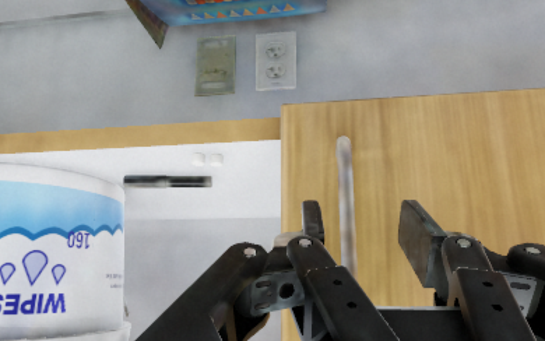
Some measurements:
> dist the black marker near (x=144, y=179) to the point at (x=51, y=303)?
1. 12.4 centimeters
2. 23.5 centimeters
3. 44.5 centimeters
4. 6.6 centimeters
1.
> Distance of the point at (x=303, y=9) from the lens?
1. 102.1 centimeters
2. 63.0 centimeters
2.
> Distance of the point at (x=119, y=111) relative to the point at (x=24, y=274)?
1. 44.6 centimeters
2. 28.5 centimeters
1.
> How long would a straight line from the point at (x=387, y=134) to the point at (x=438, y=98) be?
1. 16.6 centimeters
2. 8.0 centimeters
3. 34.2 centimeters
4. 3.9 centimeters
4.
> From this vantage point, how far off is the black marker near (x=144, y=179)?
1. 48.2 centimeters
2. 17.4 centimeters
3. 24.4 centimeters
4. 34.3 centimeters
4.
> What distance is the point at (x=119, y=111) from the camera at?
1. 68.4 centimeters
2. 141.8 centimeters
1.
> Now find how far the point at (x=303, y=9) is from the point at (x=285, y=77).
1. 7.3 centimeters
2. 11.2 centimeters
2.
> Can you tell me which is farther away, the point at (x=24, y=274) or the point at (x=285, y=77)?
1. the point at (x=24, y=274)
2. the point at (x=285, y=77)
2.
